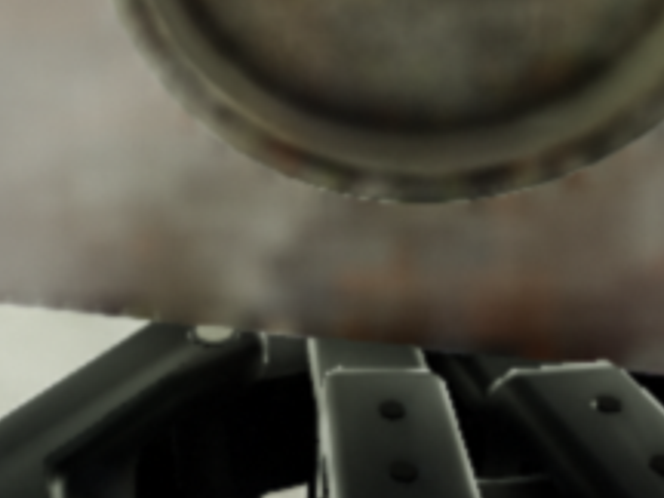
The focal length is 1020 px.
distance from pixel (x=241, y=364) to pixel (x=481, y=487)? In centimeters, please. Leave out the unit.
2.9
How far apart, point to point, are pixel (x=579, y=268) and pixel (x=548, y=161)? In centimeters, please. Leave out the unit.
1.3
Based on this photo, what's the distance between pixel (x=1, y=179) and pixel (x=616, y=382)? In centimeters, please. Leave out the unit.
6.6
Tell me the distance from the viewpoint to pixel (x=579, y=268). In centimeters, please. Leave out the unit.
11.0
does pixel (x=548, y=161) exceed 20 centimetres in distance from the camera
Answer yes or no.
no
